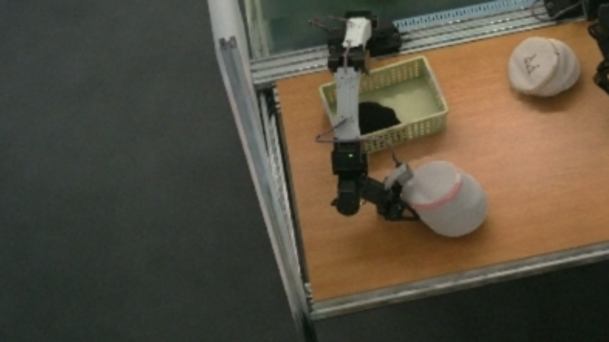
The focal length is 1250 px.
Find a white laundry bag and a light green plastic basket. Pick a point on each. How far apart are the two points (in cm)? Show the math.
White laundry bag: at (527, 65), depth ≈ 327.9 cm
Light green plastic basket: at (424, 101), depth ≈ 331.8 cm
Difference across the image ≈ 28.5 cm
Depth difference = 331.8 - 327.9 = 3.9 cm
Distance = √(difference across the image² + depth difference²) = √(28.5² + 3.9²) = 28.8 cm
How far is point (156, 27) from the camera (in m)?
4.608
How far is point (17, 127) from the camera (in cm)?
438.2
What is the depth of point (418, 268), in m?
3.020
